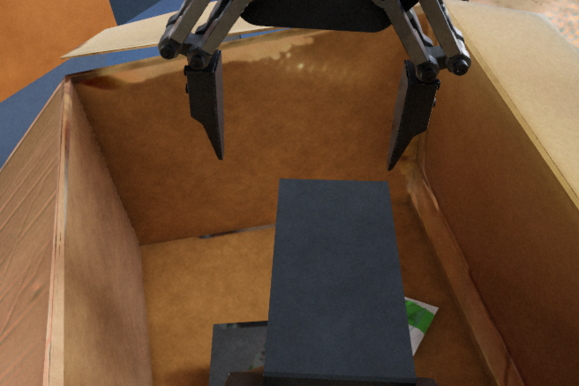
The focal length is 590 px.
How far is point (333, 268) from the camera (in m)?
0.21
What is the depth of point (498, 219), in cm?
48.3
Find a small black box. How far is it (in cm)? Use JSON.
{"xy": [359, 336], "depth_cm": 18.8}
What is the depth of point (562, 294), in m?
0.41
